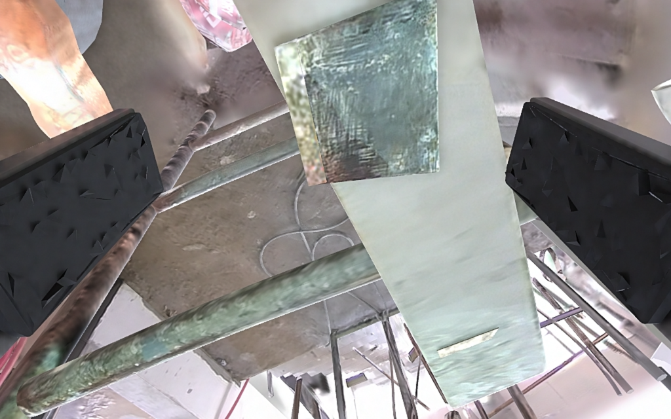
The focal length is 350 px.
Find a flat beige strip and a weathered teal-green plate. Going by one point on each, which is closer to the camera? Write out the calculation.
Flat beige strip: pixel (472, 342), depth ≈ 32.5 cm
Weathered teal-green plate: pixel (383, 94), depth ≈ 20.0 cm
Comparison: 20.0 < 32.5
Answer: weathered teal-green plate
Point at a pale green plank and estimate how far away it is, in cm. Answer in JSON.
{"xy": [432, 270], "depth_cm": 27.6}
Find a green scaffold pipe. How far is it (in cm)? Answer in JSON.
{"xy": [22, 389], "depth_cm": 37.3}
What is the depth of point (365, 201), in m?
0.24
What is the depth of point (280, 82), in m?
0.19
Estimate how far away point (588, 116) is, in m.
0.07
